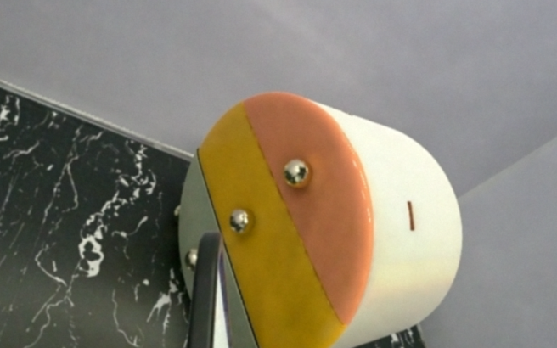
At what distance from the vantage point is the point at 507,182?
707 millimetres

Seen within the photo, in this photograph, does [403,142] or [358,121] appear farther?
[403,142]

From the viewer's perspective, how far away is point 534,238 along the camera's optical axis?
0.63m

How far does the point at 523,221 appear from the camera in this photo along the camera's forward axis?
65.2cm

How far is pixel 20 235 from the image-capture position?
0.34 m

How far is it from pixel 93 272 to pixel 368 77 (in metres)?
0.42

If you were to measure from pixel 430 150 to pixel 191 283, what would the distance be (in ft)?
1.50

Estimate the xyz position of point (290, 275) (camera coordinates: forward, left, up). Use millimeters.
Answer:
(309, -8, -78)

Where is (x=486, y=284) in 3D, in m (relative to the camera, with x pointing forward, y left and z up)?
(0.654, -0.326, -0.172)

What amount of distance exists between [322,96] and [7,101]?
404 millimetres

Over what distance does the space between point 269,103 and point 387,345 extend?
0.43m

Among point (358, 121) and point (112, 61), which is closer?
point (358, 121)

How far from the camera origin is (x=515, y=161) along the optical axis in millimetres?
710

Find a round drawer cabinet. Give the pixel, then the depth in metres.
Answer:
(338,196), 0.286 metres

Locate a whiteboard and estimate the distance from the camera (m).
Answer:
(210, 287), 0.095 m

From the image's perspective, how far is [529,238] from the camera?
2.079ft

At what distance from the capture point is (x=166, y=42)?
0.45 meters

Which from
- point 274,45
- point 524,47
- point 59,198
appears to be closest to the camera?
point 59,198

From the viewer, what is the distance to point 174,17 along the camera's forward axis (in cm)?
42.4
